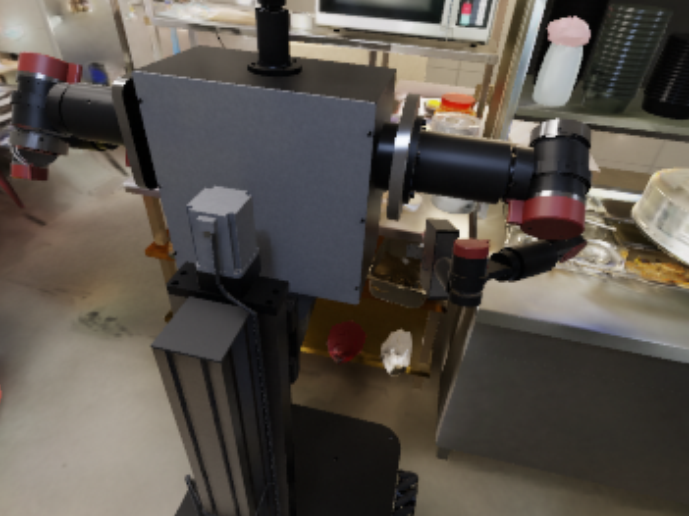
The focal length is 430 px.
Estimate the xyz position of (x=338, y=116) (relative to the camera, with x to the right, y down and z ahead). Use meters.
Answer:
(-0.007, -0.158, 0.483)

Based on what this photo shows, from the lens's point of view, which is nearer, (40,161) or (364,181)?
(364,181)

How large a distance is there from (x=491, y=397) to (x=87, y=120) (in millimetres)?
1236

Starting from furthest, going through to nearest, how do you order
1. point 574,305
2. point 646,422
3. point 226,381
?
point 646,422 > point 574,305 > point 226,381

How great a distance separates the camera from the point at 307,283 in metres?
0.643

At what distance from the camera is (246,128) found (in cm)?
51.9

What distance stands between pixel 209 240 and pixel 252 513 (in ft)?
1.525

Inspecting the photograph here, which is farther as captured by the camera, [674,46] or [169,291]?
[674,46]

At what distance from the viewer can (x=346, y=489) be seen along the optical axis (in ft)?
3.981

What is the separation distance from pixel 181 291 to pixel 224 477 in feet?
0.926

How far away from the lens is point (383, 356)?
175.9 centimetres

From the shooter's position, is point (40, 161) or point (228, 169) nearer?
point (228, 169)

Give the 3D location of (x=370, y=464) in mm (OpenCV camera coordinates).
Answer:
(73, 604, 1274)

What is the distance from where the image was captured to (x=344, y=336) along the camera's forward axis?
69.88 inches

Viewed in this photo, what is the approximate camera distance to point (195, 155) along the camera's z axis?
559 mm

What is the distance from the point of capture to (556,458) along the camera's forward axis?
1.419 m

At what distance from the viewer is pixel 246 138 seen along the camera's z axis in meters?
0.527

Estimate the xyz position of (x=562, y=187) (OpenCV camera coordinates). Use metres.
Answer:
(0.257, -0.084, 0.507)

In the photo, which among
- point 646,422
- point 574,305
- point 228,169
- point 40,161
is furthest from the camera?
point 646,422

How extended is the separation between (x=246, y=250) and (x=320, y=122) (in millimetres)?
168

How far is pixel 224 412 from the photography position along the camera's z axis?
50.9cm

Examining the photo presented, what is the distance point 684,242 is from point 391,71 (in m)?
1.110

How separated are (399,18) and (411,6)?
0.044 meters
